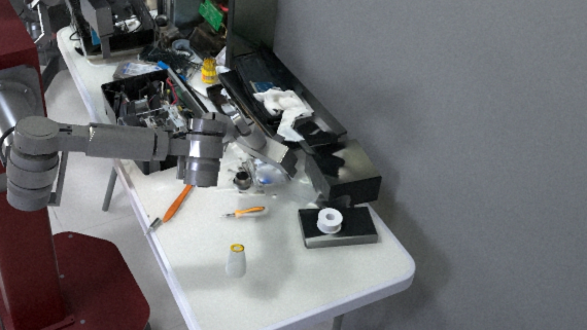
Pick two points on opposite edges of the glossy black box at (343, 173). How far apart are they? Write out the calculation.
True span ≈ 16.8 cm
Edge pixels: (311, 182), (374, 165)
Span in the image = √((374 − 311)² + (182 − 165)²) = 65 px
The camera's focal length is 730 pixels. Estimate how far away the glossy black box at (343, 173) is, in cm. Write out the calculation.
Depth = focal length × true span ÷ span in the image = 730 × 16.8 ÷ 65 = 188.7 cm
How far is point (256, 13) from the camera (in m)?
2.125
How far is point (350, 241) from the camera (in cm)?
171.4
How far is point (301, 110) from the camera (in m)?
1.934
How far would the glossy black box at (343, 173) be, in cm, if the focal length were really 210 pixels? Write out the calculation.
Depth = focal length × true span ÷ span in the image = 210 × 16.8 ÷ 65 = 54.3 cm
